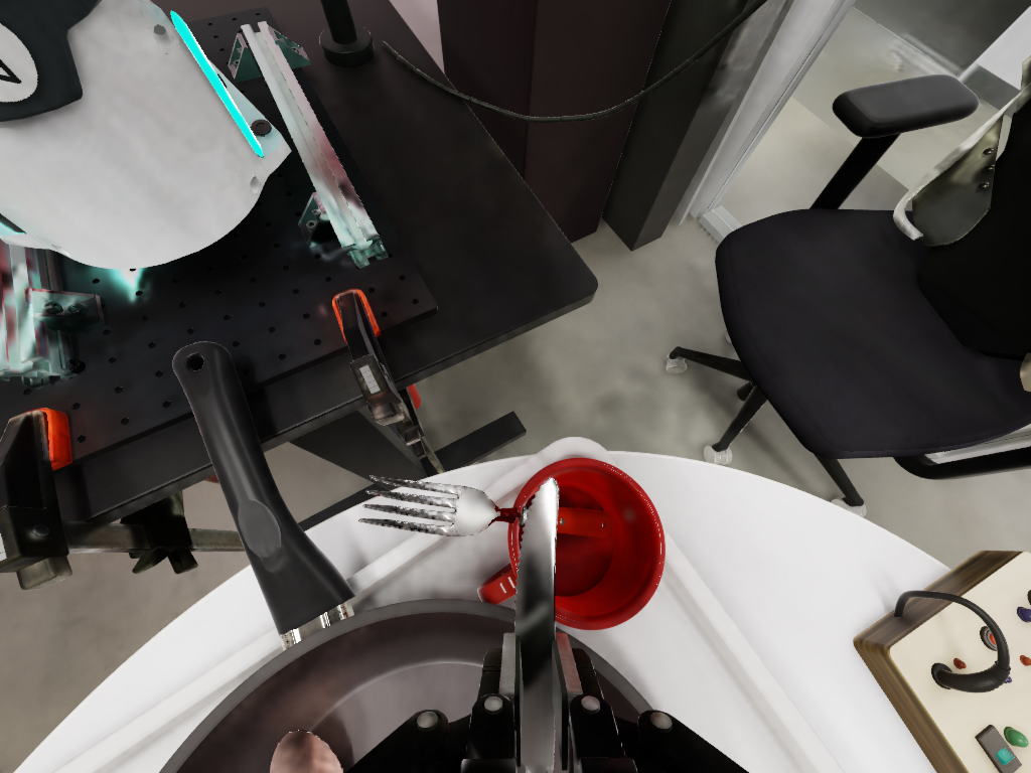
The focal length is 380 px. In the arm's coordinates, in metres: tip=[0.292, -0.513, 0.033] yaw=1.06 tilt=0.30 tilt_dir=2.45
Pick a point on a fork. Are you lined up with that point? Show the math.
Fork: pixel (466, 517)
Where the gripper would land: (521, 623)
Offset right in the picture ~ -0.031 m
Offset up in the picture ~ 0.055 m
Picture right, in the arm's axes = (cos(yaw), sin(yaw)) = (cos(1.06), sin(1.06)) = (0.489, 0.872)
Picture up, in the arm's axes = (-sin(yaw), cos(yaw)) = (-0.872, 0.489)
Move = offset right * picture right + offset up * picture up = -0.031 * (0.489, 0.872) + 0.055 * (-0.872, 0.489) = (-0.063, 0.000) m
Target = tip + move = (0.292, -0.513) + (-0.063, 0.000) = (0.229, -0.513) m
Distance to move = sqrt((-0.063)**2 + 0.000**2) = 0.063 m
Lined up (within 0.02 m)? 0.063 >= 0.02, so no
